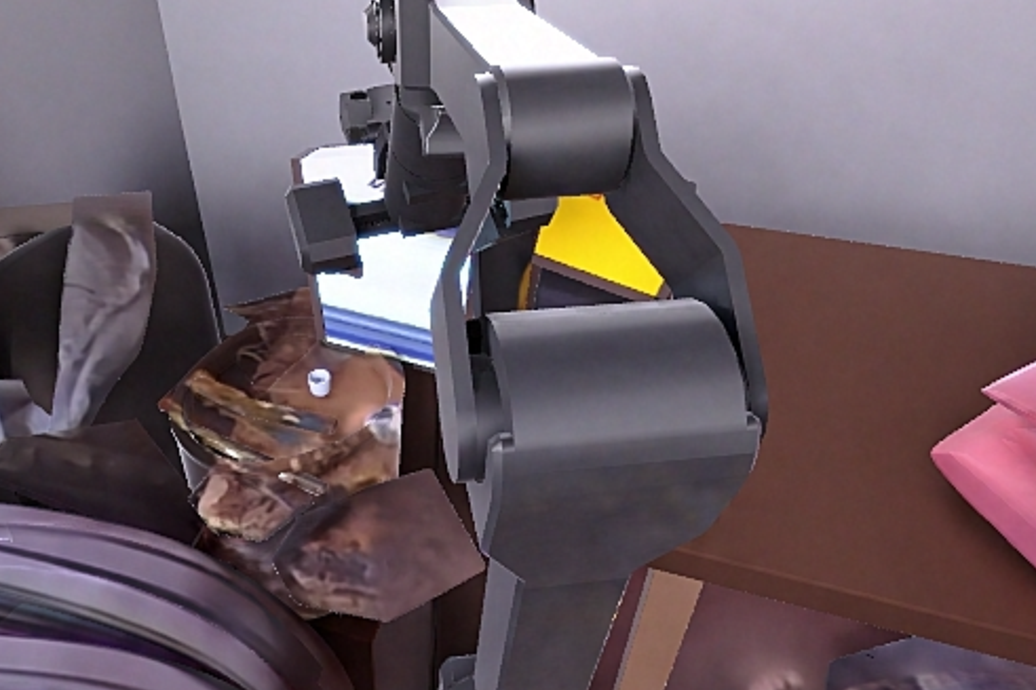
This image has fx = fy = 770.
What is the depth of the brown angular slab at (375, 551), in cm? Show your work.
Real size ≈ 16.2 cm
Opposite edges: (291, 597), (453, 509)
Size in pixels = √((453 − 291)² + (597 − 509)²) = 184 px
Distance = focal length × real size ÷ size in pixels = 770 × 16.2 ÷ 184 = 67.8 cm
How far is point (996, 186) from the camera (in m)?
1.651
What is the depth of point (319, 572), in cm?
64.6
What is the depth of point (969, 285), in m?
1.089
